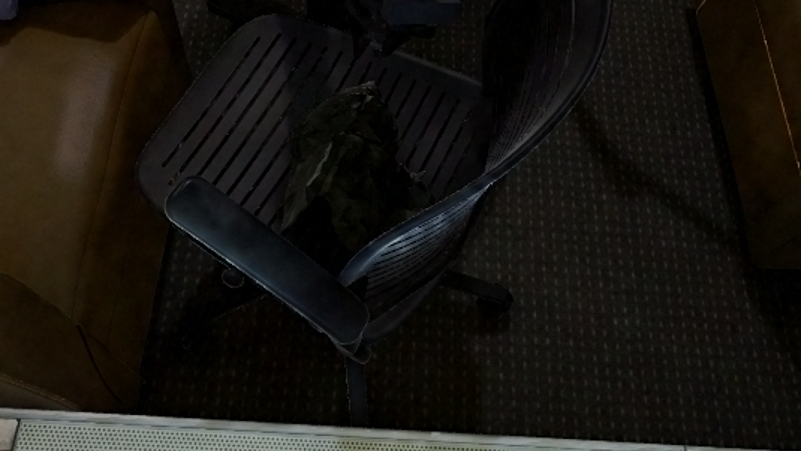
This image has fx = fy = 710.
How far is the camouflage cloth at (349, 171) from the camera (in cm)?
110.1
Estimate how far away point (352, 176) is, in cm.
96.7
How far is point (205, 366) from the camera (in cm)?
139.7
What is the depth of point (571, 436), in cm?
141.2
